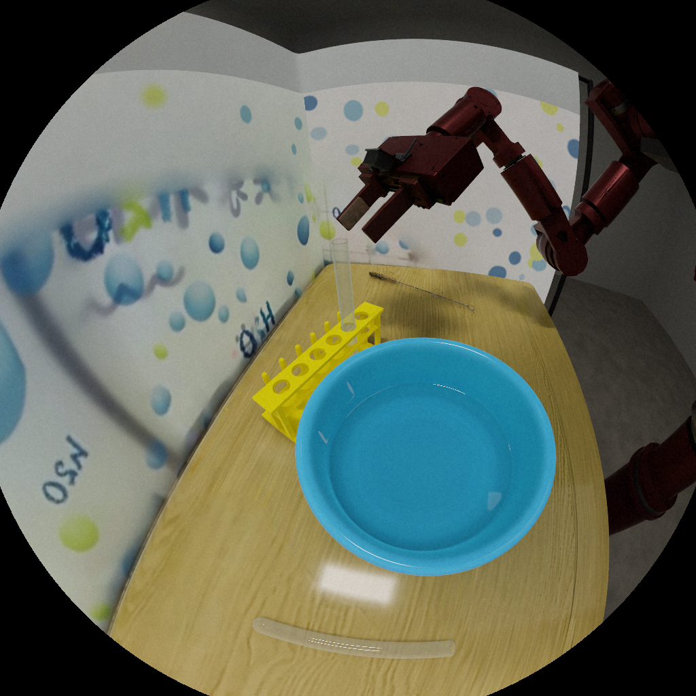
Prompt: distance from camera to the blue plastic basin at pixel [370, 450]? (Unit: centimeters) Return JSON.
Response: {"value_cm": 28.6}

Prompt: Of the two, the clear test tube at pixel [281, 628] and the yellow test tube rack at pixel [293, 399], which one is farther back? Return JSON.
Response: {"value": "yellow test tube rack"}

Prompt: Measured from the camera, is point [424, 311] farther than point [368, 161]? Return JSON.
Response: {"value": true}

Prompt: Is point [399, 301] less than 30cm out from the lens? Return JSON.
Response: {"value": false}

Prompt: Does the gap between the lens and point [544, 527] exceed 8.2cm? Return JSON.
Response: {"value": true}

Prompt: How much is the distance from the yellow test tube rack at pixel [293, 399] to point [424, 311]? (Unit: centimeters) Return JSON.
Response: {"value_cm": 31.4}

Prompt: Please give distance of point [399, 301] from the blue plastic basin at pixel [370, 450]. (Unit: centimeters) Return JSON.
Response: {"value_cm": 35.1}

Prompt: Point [292, 516] is how far from the camera? (Unit: centimeters) Return JSON.
Response: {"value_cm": 24.7}

